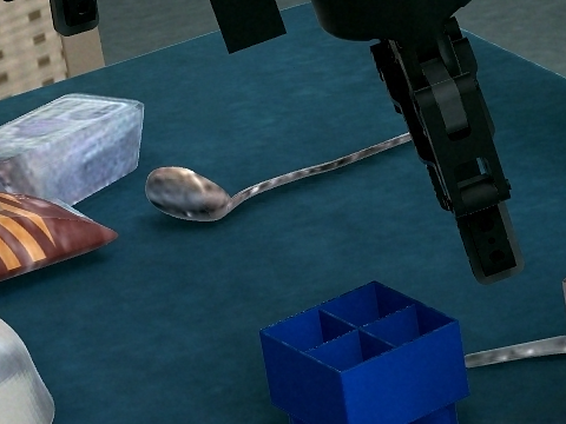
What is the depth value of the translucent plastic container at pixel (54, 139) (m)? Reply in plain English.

The estimated depth of the translucent plastic container at pixel (54, 139) from the camera is 1.57m.

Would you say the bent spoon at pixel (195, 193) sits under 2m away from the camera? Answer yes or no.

yes

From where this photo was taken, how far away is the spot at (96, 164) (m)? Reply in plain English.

From the viewpoint of this photo, the spot at (96, 164) is 1.59m away.

